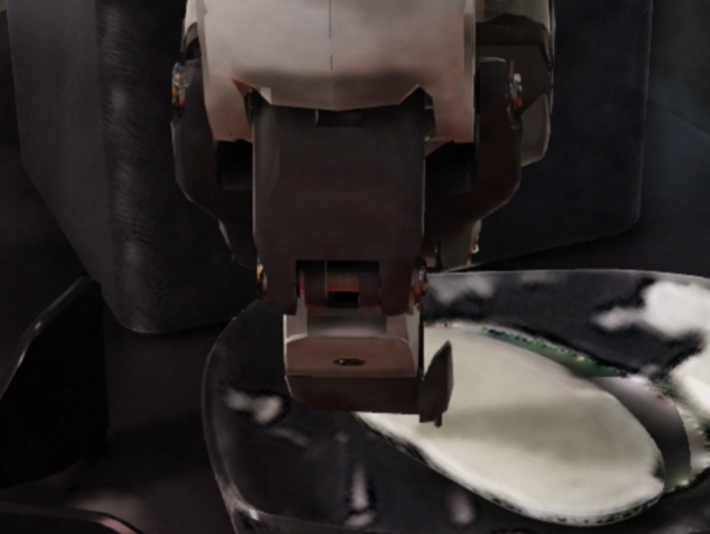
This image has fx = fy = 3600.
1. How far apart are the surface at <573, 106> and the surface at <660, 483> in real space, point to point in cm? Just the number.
9.7
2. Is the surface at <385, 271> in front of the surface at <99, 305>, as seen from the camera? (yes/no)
Yes.
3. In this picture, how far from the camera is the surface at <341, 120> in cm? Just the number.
50.7
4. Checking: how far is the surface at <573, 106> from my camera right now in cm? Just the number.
65.6
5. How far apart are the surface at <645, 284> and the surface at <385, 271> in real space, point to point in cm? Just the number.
13.1
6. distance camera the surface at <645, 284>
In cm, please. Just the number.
62.7
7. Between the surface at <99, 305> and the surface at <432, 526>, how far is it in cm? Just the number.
7.1
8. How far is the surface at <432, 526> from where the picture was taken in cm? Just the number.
58.5
